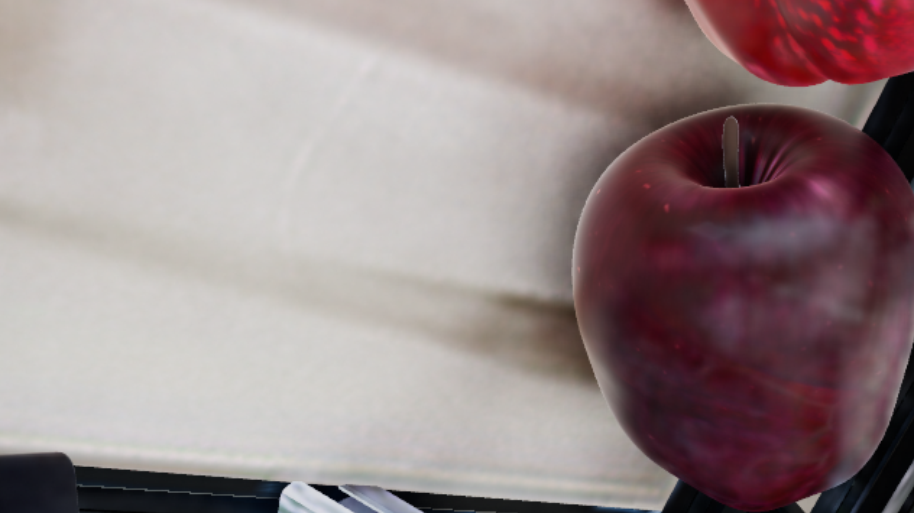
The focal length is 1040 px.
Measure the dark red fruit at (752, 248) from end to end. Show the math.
True size ≈ 8.1 cm
Edges: (704, 492), (781, 104)
Size in the image = √((781 - 704)² + (492 - 104)²) = 396 px
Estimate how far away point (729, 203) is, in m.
0.180
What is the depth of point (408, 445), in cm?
23.8
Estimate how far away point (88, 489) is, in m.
0.217
